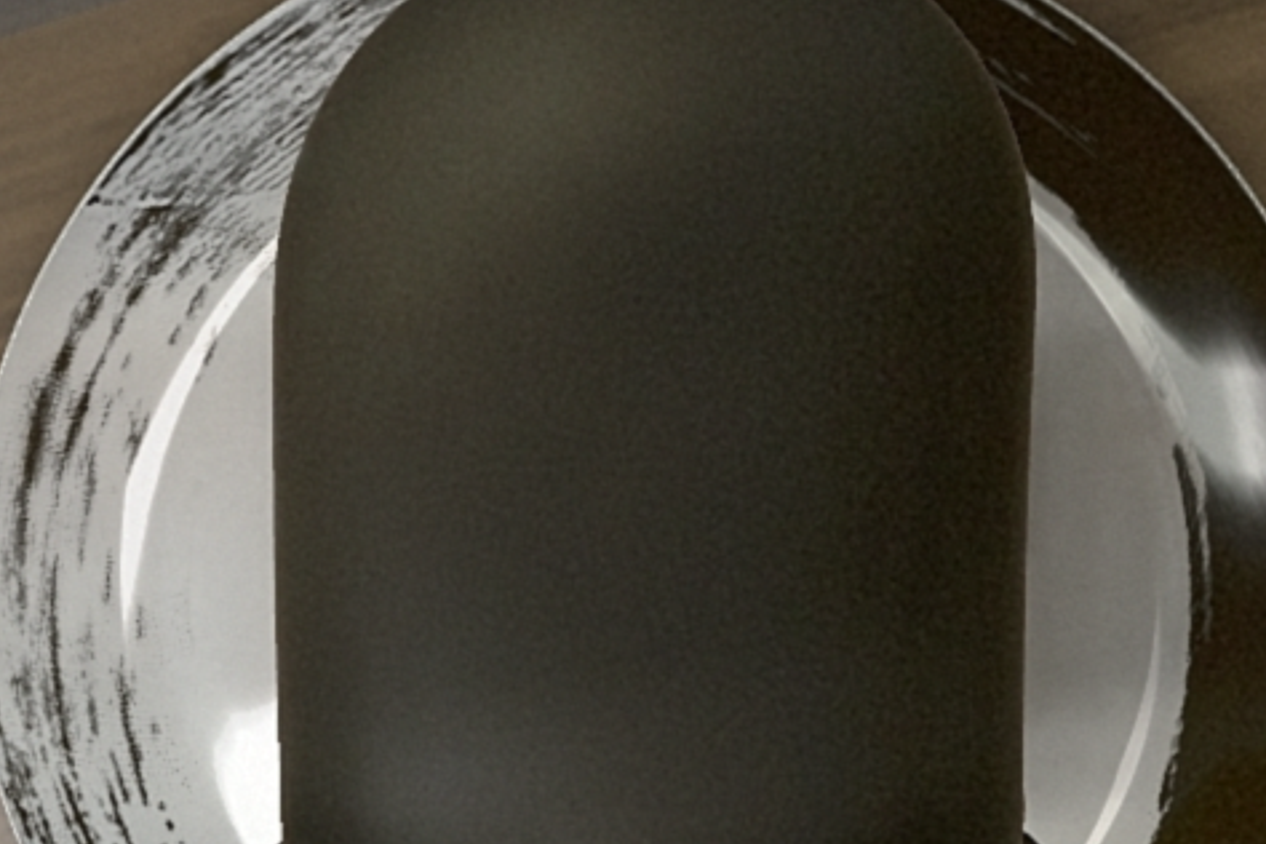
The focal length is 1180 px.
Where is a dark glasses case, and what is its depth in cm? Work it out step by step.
Pixel: (666, 193)
Edge pixels: (272, 523), (1028, 523)
Apparent size = 1028 - 272 = 756 px
Real size ~ 5.9 cm
Distance = focal length * real size / apparent size = 1180 * 5.9 / 756 = 9.2 cm
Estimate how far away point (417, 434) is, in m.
0.09
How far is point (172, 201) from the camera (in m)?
0.21
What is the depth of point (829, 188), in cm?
8.7
